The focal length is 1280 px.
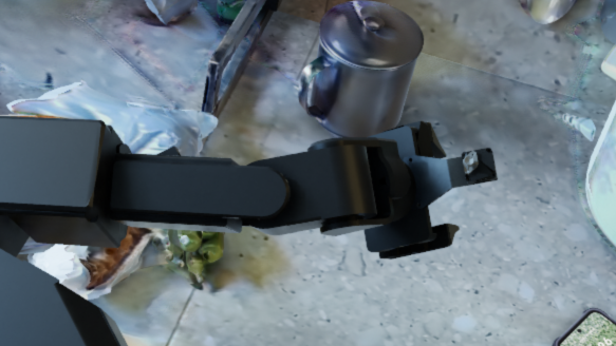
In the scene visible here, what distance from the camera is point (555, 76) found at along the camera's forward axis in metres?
1.635

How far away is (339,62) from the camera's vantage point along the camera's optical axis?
1466 millimetres

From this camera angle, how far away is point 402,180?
1.085 meters

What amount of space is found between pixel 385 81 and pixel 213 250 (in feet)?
0.933

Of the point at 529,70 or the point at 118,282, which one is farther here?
the point at 529,70

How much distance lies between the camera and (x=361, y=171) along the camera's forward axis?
105.0cm

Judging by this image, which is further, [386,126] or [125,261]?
[386,126]

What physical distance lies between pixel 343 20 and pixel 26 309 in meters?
0.616

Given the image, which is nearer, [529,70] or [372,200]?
[372,200]

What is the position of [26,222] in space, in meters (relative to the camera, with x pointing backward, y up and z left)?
(-1.060, -0.041, 0.234)

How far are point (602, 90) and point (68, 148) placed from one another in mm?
816

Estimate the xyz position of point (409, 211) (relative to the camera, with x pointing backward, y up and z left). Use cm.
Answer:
(-112.0, -3.4, -8.8)

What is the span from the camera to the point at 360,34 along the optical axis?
4.859ft

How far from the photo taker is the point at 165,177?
41.29 inches

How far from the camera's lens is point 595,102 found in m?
1.645

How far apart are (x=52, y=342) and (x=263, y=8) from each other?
29.21 inches

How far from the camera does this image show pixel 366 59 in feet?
4.781

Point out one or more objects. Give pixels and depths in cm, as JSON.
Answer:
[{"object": "steel mug", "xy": [354, 114], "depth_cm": 150.9}]
